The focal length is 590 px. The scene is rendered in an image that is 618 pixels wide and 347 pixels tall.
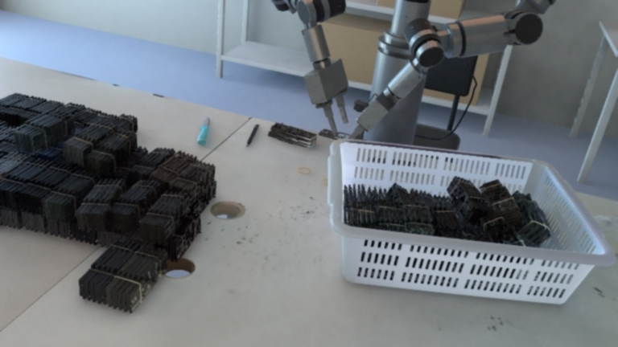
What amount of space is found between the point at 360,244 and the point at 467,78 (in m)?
1.565

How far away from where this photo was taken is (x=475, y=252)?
3.300 feet

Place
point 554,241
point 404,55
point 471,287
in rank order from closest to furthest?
point 471,287
point 554,241
point 404,55

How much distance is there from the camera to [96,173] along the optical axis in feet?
3.745

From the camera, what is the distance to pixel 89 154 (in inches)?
45.08

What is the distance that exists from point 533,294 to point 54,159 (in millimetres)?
968

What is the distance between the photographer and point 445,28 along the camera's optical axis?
1369 millimetres

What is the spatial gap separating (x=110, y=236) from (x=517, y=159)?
33.75 inches

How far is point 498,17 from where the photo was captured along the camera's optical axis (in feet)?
4.447

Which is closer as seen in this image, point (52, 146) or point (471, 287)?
point (471, 287)

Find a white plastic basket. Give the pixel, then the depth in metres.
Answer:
[342, 159], 1.293 metres

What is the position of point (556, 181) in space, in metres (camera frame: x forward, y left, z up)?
(1.232, -0.515, -0.018)

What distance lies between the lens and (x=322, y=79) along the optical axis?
4.655 ft

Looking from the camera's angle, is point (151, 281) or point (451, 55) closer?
point (151, 281)

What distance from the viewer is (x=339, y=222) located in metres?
0.992

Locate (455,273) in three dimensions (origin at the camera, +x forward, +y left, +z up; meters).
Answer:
(1.040, -0.257, -0.176)

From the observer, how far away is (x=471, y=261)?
1019mm

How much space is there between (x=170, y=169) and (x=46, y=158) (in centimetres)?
25.0
